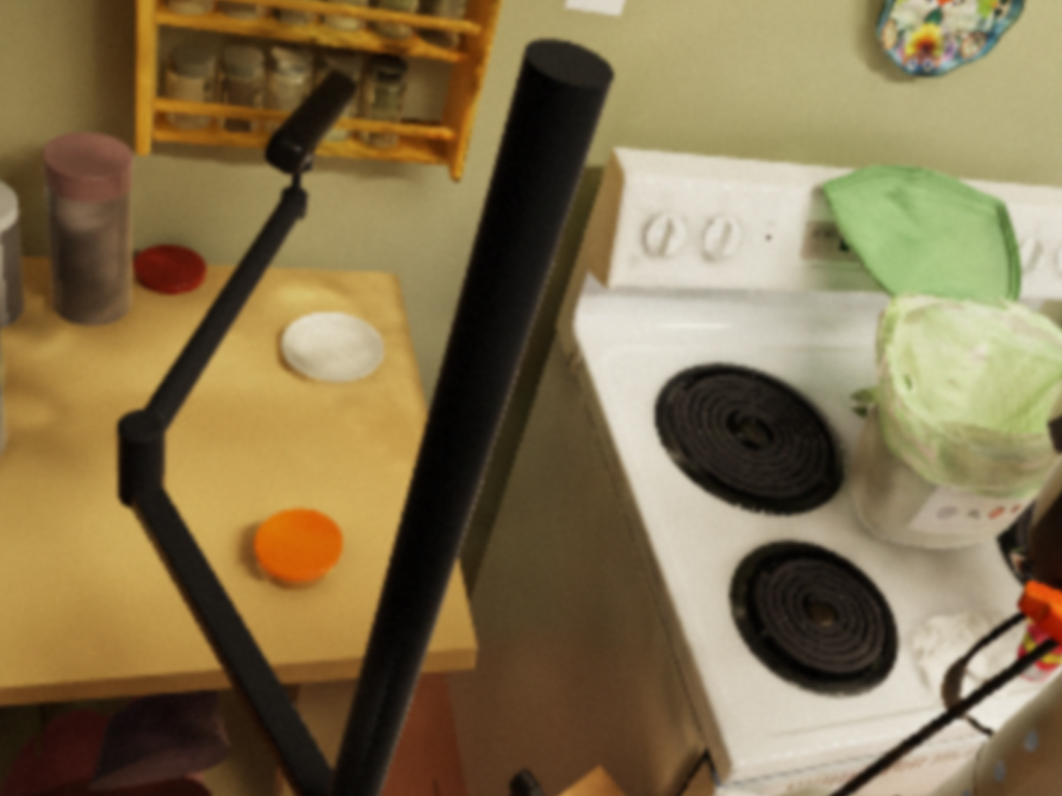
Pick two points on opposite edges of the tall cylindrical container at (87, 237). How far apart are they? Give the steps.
True span ≈ 20.6 cm
Edge pixels: (87, 133), (87, 327)
Apparent span = 327 - 133 = 194 px
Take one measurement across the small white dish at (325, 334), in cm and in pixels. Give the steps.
True span ≈ 10.6 cm
Edge pixels: (283, 346), (383, 346)
Apparent span = 383 - 283 = 100 px
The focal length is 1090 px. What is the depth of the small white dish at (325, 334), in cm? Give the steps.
Depth = focal length · true span / apparent span = 1090 · 10.6 / 100 = 115.5 cm
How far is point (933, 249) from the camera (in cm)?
136.8
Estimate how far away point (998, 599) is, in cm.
126.6
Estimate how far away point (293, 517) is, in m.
1.014
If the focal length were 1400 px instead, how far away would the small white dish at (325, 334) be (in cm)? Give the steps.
Depth = focal length · true span / apparent span = 1400 · 10.6 / 100 = 148.4 cm
